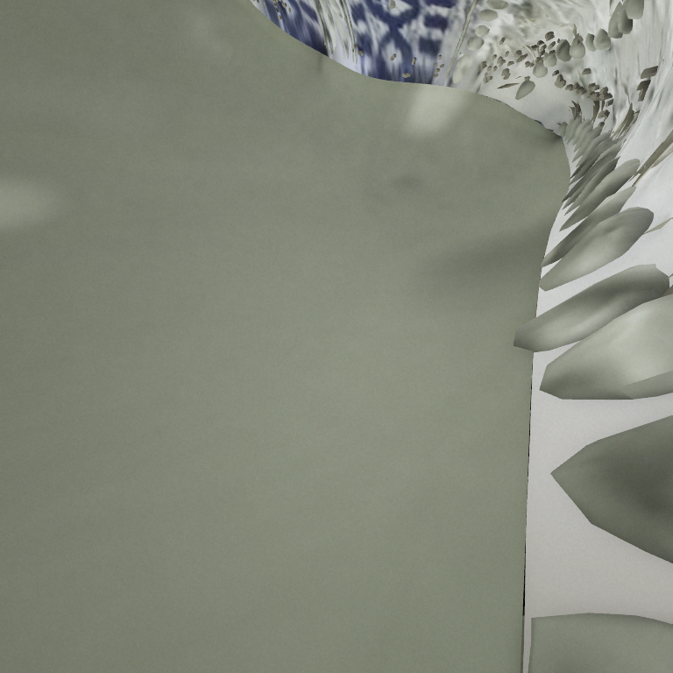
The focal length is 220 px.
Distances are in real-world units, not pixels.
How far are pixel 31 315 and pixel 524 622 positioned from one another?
178 mm

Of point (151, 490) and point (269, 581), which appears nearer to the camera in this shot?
point (269, 581)

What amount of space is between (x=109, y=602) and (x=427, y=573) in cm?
6.3

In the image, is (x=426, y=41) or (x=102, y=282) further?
(x=426, y=41)

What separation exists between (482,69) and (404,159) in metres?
0.073

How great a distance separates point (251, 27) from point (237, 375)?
39.5 cm

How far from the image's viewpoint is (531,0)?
112 millimetres

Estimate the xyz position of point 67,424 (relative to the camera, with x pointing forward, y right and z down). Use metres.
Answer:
(0.075, -0.091, 0.030)

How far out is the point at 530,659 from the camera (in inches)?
0.83

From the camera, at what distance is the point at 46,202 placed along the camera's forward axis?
0.132 metres

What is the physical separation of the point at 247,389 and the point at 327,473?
0.043 metres

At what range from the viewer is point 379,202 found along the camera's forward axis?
7.06 inches

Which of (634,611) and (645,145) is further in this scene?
(645,145)

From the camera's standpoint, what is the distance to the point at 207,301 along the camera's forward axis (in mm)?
113

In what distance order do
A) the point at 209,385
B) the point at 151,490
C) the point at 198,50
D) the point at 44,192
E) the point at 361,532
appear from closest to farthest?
the point at 361,532
the point at 151,490
the point at 209,385
the point at 44,192
the point at 198,50

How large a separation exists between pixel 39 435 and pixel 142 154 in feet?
0.689

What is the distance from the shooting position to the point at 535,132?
17.4cm

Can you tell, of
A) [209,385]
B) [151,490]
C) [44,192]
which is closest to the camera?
[151,490]

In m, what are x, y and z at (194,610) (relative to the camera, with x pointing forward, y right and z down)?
(0.040, -0.026, 0.049)

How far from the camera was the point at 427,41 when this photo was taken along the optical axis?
0.165 m

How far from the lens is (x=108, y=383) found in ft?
0.278

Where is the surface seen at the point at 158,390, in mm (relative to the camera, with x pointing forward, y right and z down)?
(83, -67, 20)

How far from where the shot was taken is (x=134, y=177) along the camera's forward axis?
16.0 centimetres
